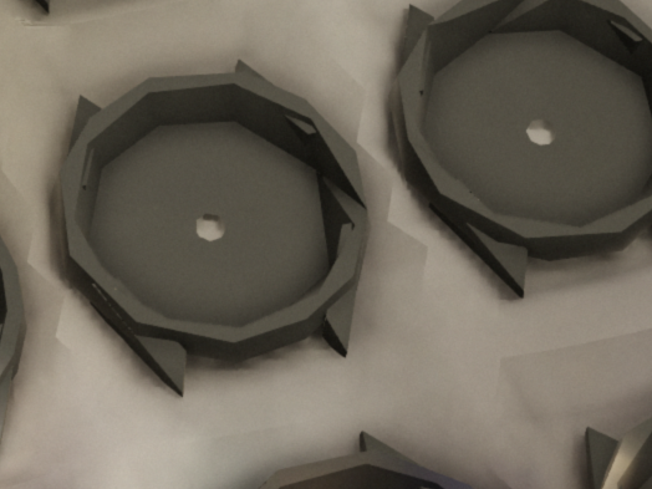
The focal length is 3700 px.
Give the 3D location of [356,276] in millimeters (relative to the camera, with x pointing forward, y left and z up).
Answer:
(533, -4, -5)

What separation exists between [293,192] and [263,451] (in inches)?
1.73

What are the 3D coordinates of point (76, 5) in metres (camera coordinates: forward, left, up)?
(0.557, 0.038, 0.036)

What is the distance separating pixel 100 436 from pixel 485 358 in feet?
0.185

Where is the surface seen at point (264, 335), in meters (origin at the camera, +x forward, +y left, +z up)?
(0.524, 0.009, -0.013)

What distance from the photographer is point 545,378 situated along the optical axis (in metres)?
0.529

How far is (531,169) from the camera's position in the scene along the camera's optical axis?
550mm

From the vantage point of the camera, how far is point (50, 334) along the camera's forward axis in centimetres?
52.2

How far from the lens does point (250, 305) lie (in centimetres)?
53.3

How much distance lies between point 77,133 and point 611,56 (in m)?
0.083

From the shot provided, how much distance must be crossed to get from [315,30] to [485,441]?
71 mm

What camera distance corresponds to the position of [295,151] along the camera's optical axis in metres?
0.546

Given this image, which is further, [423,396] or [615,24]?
[615,24]

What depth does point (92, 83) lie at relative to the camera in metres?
0.550

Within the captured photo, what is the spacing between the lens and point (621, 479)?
0.519 metres

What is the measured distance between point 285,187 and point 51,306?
1.61 inches

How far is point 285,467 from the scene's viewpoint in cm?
52.1

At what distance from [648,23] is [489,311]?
5.9 cm

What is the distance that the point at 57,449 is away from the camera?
513mm
